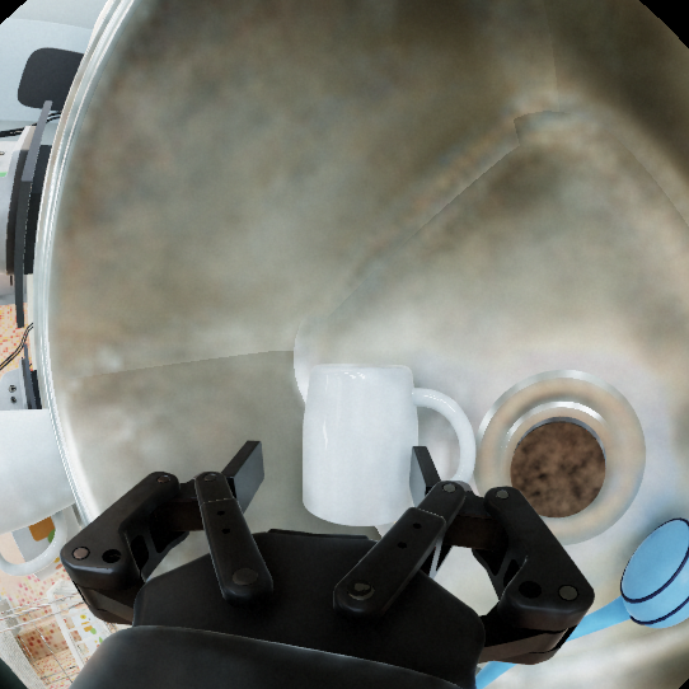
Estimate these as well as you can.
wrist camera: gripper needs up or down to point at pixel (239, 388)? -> up
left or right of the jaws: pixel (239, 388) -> left
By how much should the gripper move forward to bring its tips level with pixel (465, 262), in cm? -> 2.6 cm
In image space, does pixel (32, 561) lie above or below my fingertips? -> below
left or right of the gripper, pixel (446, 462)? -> right
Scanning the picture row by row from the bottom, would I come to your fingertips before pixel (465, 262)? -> yes
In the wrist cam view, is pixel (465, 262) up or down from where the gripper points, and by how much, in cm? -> 9.9 cm up
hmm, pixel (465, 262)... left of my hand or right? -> right
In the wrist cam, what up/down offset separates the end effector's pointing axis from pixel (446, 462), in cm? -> 1.9 cm down
